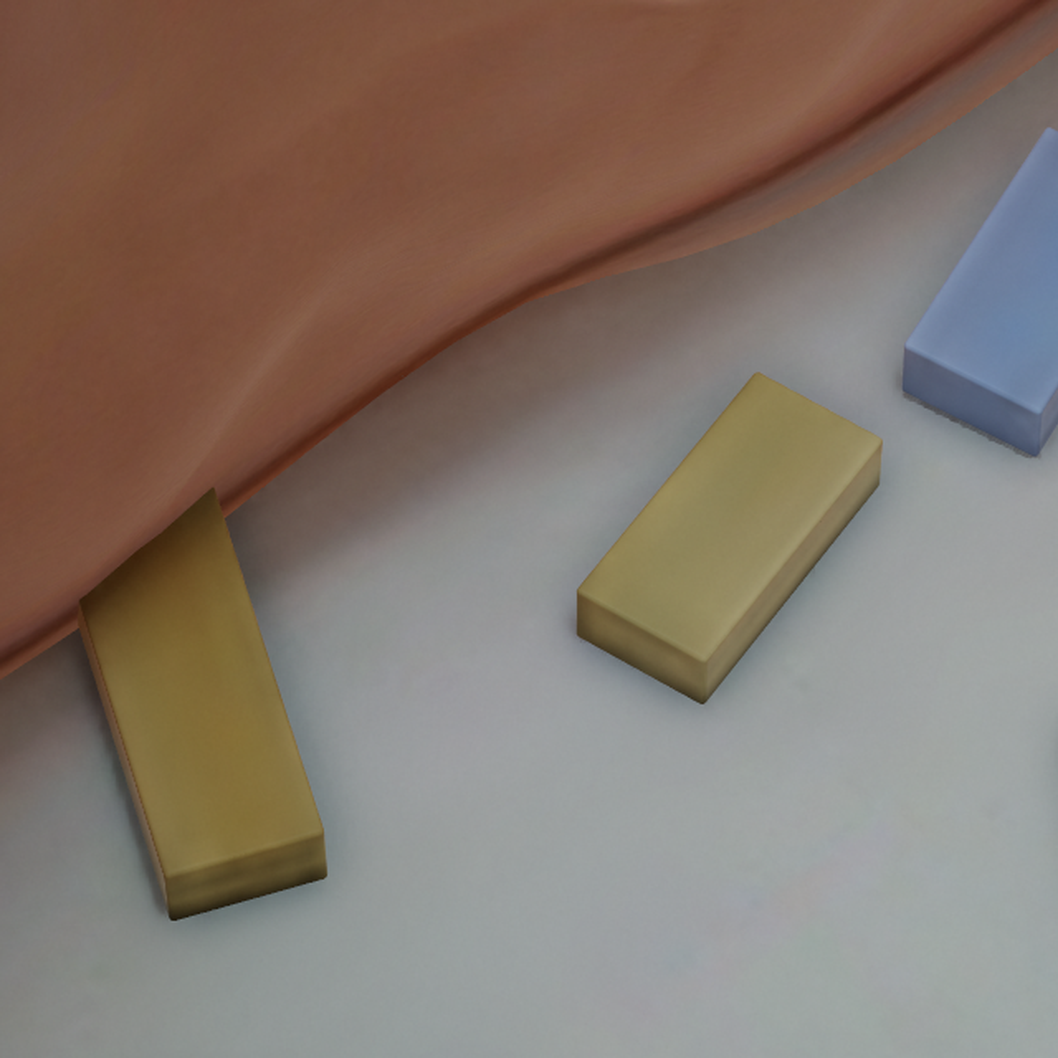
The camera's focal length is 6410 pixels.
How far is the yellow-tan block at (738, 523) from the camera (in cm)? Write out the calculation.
Actual size ≈ 6.0 cm
Opposite edges: (626, 664), (829, 410)
Size in pixels = √((829 - 626)² + (664 - 410)²) = 325 px
Distance = focal length · actual size / size in pixels = 6410 · 6.0 / 325 = 118.3 cm
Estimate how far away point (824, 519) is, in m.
1.12
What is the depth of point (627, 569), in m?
1.11
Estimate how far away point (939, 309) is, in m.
1.15
